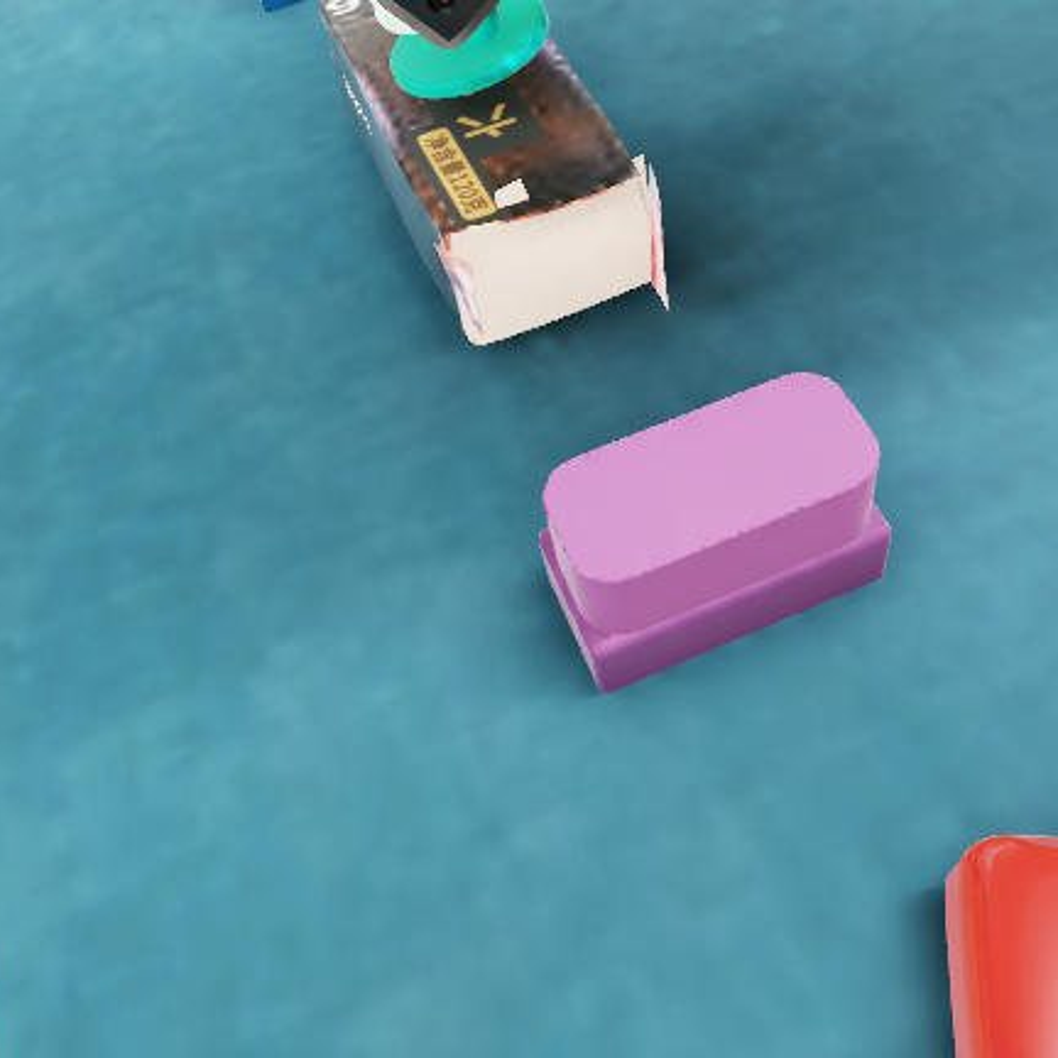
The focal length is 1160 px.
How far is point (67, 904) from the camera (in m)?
0.223
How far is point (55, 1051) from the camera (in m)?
0.209
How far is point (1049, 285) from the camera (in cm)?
28.4
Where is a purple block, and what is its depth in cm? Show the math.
Pixel: (669, 515)
Endpoints: (553, 591), (879, 454)
Apparent size = √((879 - 553)² + (591 - 454)²) = 354 px
Physical size ≈ 6.9 cm
Depth = focal length × physical size / apparent size = 1160 × 6.9 / 354 = 22.6 cm
